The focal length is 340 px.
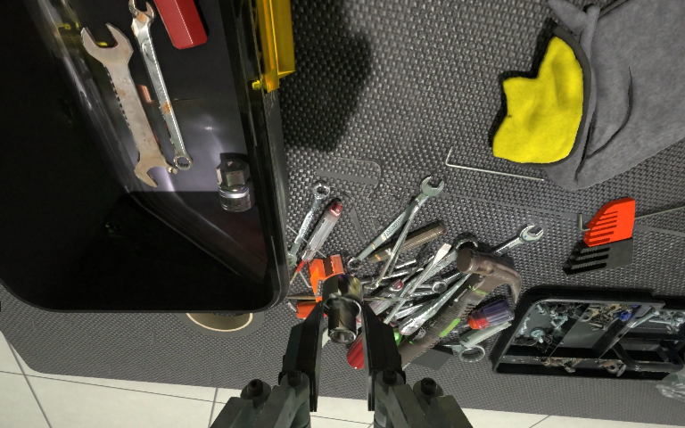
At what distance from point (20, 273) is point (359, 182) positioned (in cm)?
25.7

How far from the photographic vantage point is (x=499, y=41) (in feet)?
0.791

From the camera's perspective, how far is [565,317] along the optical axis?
0.417m

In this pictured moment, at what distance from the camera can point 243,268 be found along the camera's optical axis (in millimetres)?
257

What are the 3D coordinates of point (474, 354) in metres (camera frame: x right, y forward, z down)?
(0.193, 0.493, 0.207)

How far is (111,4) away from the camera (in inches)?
8.85

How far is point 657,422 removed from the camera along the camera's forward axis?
63.4 centimetres

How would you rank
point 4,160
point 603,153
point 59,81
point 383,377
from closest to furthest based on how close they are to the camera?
point 383,377 → point 4,160 → point 59,81 → point 603,153

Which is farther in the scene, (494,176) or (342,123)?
(494,176)

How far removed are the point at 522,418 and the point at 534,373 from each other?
21.8 cm

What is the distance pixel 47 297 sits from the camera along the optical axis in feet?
0.764

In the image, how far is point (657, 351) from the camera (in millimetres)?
474

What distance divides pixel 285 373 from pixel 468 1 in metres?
0.250

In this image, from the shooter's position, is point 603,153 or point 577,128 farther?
point 603,153

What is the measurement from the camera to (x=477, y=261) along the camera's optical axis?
13.11 inches

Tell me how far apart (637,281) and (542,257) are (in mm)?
131

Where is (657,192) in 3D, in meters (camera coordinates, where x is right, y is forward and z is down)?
(0.300, 0.319, -0.021)
